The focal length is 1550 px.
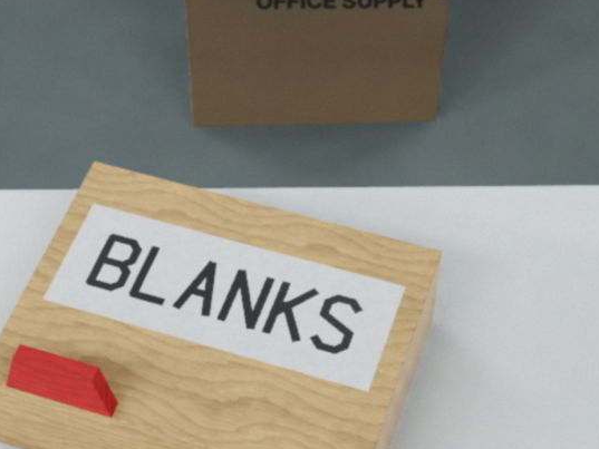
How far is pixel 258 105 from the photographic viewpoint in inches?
73.12

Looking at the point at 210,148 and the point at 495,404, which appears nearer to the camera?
the point at 495,404

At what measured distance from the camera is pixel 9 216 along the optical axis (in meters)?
0.697

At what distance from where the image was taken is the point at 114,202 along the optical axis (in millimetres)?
642

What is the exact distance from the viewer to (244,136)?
1874mm

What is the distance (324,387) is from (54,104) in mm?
1371

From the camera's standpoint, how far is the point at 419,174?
183.9cm

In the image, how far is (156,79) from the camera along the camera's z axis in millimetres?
1932

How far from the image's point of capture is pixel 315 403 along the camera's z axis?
1.907 ft

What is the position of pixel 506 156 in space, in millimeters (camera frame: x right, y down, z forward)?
(246, -81, 1858)

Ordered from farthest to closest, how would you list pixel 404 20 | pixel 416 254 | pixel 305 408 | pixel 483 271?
pixel 404 20
pixel 483 271
pixel 416 254
pixel 305 408

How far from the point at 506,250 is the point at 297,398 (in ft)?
0.492

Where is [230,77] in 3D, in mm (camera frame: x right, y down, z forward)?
(-81, -173, 1819)

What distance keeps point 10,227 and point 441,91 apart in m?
1.279

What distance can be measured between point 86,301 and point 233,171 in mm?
1233

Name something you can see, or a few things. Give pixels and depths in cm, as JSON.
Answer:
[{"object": "wooden box", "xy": [295, 407], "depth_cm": 58.0}]

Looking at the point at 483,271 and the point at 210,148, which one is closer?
the point at 483,271

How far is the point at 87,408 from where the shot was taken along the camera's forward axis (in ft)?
1.891
